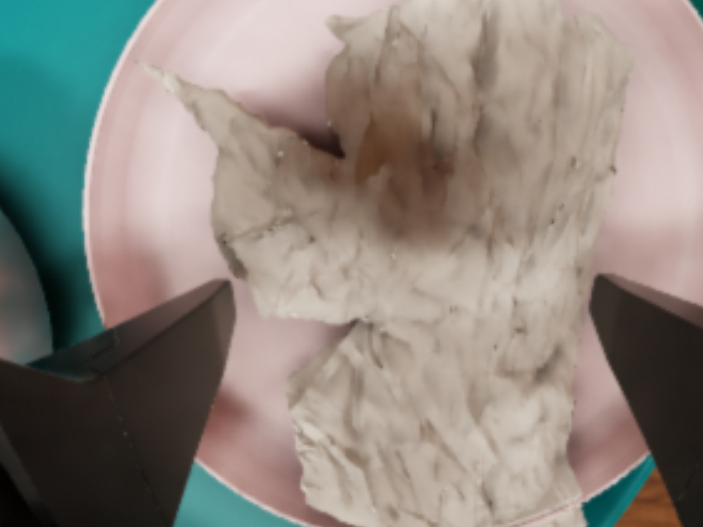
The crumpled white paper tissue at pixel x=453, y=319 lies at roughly 121 millimeters from the camera.
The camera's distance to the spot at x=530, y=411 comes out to 132 millimeters.
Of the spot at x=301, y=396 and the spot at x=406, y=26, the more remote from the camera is the spot at x=301, y=396.
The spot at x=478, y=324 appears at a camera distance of 123 millimeters.
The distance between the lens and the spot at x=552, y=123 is 105 millimeters.
